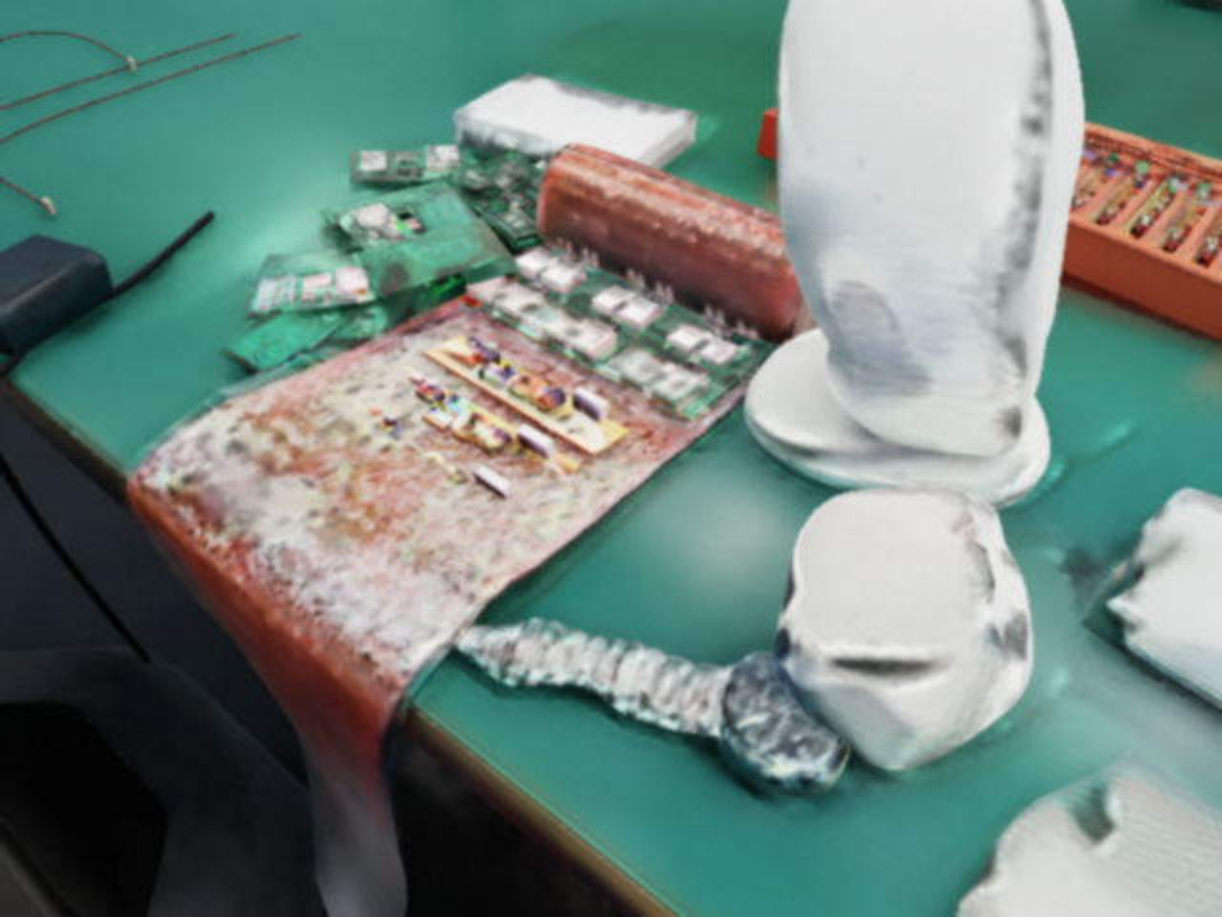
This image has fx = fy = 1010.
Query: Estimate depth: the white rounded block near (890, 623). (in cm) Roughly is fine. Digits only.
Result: 29
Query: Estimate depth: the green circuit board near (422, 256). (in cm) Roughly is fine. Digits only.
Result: 47
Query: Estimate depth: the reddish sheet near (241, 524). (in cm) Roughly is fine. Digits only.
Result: 37
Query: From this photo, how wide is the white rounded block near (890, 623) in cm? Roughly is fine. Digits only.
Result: 8
